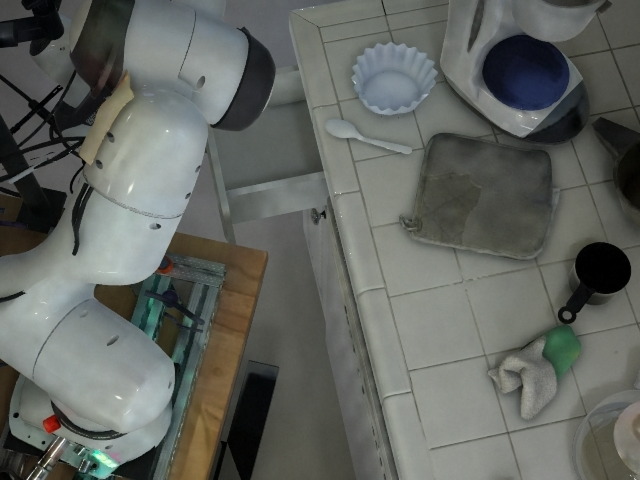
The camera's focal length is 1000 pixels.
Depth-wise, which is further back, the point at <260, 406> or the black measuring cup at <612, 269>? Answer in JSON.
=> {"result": "point at <260, 406>"}
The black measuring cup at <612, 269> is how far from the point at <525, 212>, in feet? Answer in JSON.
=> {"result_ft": 0.5}
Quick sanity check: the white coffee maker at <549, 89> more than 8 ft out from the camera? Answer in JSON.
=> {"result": false}
